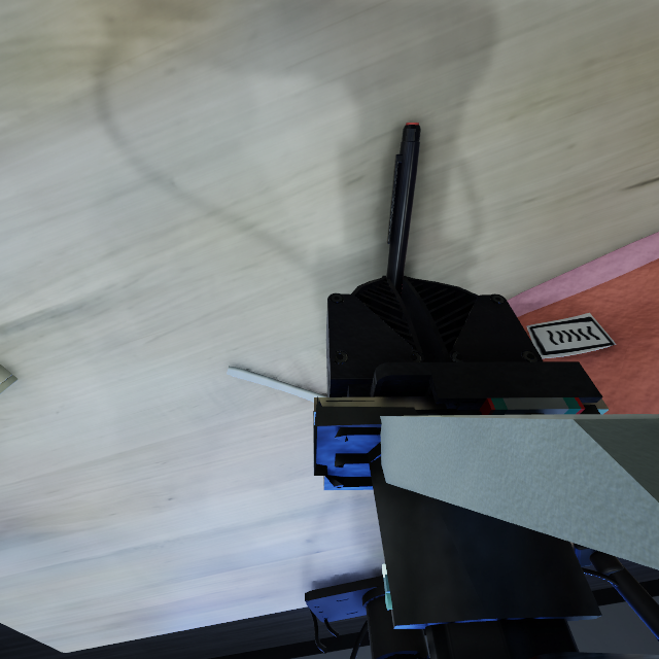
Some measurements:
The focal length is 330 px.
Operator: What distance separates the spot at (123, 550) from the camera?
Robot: 37.2 cm
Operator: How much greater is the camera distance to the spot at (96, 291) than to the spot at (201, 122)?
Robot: 4.5 cm
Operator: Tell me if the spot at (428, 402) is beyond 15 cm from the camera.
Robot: No
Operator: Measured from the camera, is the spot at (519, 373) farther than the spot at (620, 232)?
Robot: No
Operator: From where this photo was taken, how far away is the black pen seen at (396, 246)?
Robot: 19.2 cm
